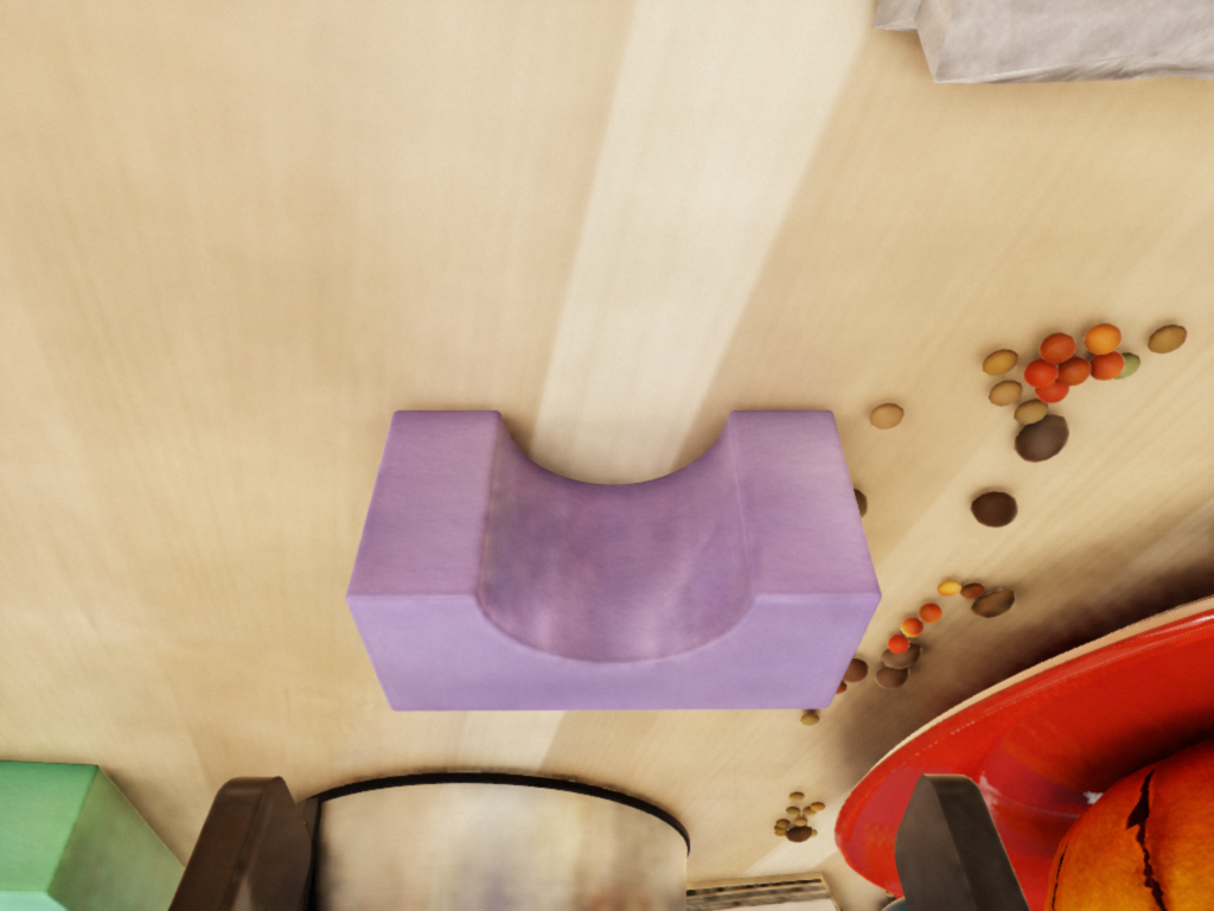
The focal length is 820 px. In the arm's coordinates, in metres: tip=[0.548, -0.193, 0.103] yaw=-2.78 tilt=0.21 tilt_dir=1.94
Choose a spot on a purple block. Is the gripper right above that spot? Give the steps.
Purple block: at (618, 590)
Spot straight below the gripper: (600, 675)
Gap right in the picture ≈ 0.002 m
Gap up in the picture ≈ 0.003 m
Picture right, in the arm's axes = (cos(yaw), sin(yaw)) = (cos(-2.78), sin(-2.78)) = (-0.935, -0.354)
Picture up, in the arm's axes = (-sin(yaw), cos(yaw)) = (0.354, -0.935)
Move = gap right × picture right + gap up × picture up = 0.002 × (-0.935, -0.354) + 0.003 × (0.354, -0.935) = (-0.001, -0.004) m
Target = tip + move = (0.548, -0.193) + (-0.001, -0.004) = (0.547, -0.197) m
Length of the move = √((-0.001)² + (-0.004)²) = 0.004 m
Lined up (within 0.02 m)? 0.004 < 0.02, so yes
